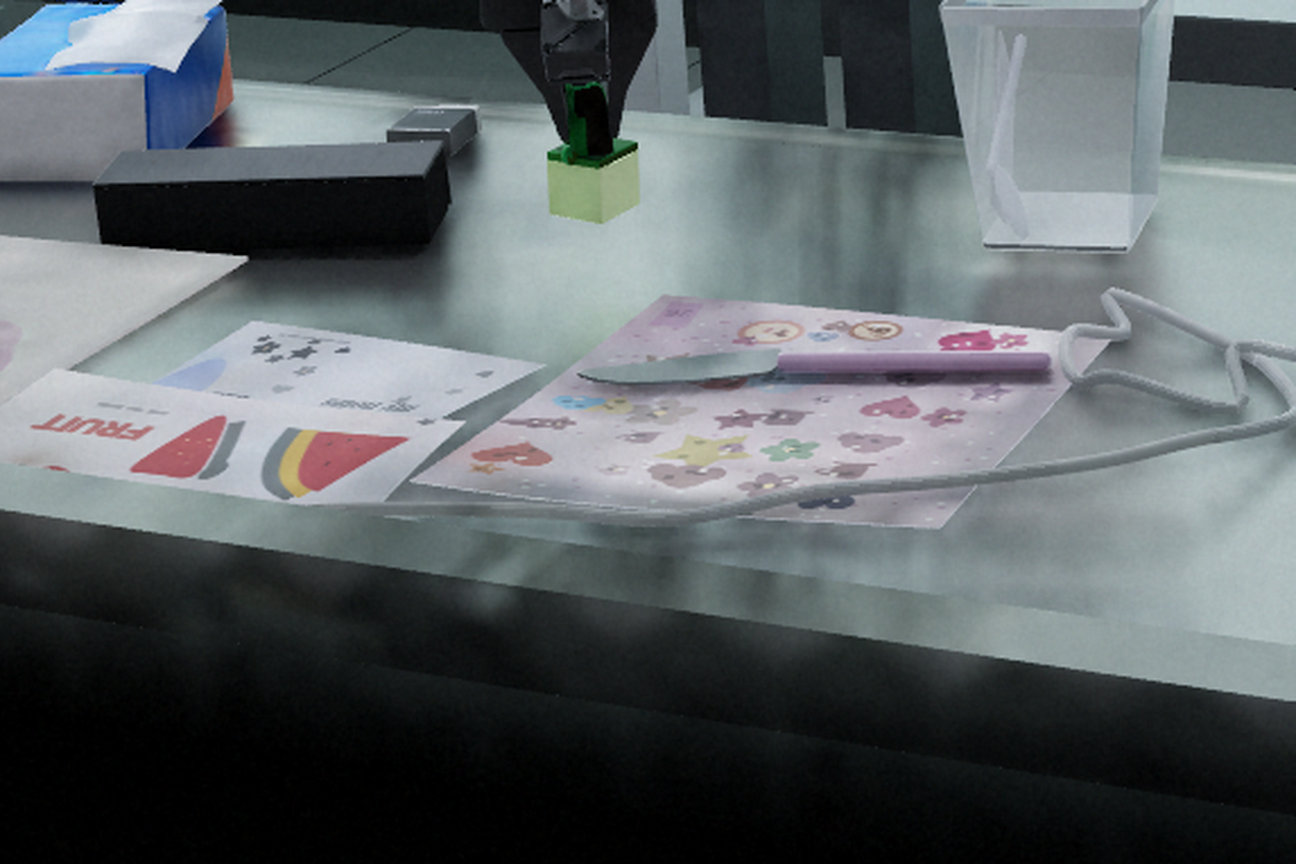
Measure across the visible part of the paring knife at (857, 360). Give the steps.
True size ≈ 18.9 cm
Edge pixels: (577, 371), (1049, 354)
Size in the image = sqrt((1049 - 577)^2 + (371 - 354)^2) = 472 px
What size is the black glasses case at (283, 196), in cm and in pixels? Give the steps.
True size ≈ 16.1 cm
Edge pixels: (95, 202), (449, 191)
Size in the image = sqrt((449 - 95)^2 + (202 - 191)^2) = 354 px
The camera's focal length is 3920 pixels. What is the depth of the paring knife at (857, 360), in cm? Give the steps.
Distance = focal length * true size / size in the image = 3920 * 18.9 / 472 = 157.0 cm
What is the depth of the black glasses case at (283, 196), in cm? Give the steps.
Distance = focal length * true size / size in the image = 3920 * 16.1 / 354 = 178.3 cm
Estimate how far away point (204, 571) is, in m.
1.36
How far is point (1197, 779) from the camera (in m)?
1.20
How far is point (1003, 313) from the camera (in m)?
1.62
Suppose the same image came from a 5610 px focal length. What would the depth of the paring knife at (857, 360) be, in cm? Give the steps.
Distance = focal length * true size / size in the image = 5610 * 18.9 / 472 = 224.6 cm
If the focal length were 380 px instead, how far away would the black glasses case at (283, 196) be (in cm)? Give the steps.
Distance = focal length * true size / size in the image = 380 * 16.1 / 354 = 17.3 cm
